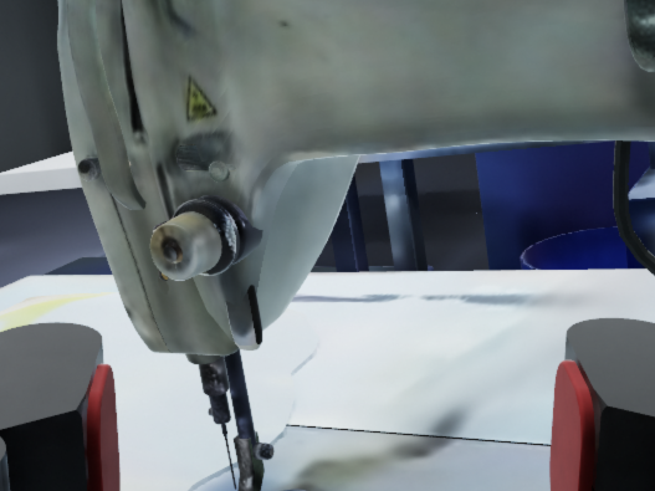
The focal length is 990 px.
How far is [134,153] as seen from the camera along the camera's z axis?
0.343 metres

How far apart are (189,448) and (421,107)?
0.254m

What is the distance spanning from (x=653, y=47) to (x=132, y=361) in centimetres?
41.7

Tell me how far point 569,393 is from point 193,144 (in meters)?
0.172

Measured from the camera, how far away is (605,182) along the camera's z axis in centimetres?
206.1

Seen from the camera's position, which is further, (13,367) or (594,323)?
(594,323)

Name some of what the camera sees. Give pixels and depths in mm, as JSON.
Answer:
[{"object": "needle bar", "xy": [218, 403], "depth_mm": 391}, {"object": "thread tension knob", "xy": [189, 245], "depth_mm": 307}]

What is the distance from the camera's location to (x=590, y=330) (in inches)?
8.44

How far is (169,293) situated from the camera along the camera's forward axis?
36.7 centimetres

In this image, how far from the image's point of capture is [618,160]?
38.7 centimetres

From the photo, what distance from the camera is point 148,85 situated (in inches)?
13.04

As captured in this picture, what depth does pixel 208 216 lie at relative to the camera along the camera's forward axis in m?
0.321

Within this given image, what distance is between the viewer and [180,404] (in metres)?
0.517

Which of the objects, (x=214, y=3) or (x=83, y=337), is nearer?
(x=83, y=337)

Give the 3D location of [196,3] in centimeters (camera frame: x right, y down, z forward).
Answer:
(-4.1, -7.6, 30.7)

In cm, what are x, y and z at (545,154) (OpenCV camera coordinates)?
(46.0, -19.2, 210.2)

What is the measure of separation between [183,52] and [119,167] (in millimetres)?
42

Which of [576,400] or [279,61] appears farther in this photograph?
[279,61]
